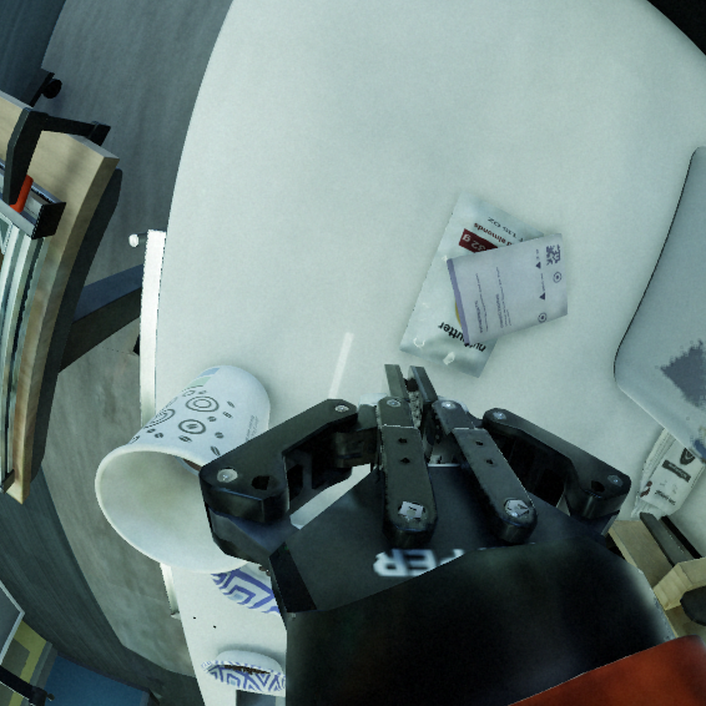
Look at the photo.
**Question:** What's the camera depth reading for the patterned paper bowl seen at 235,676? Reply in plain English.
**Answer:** Approximately 16.8 in.

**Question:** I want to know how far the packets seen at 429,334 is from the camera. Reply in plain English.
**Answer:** Roughly 9.0 in from the viewpoint.

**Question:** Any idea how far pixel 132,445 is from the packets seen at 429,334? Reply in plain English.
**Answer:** My estimate is 7.0 in.

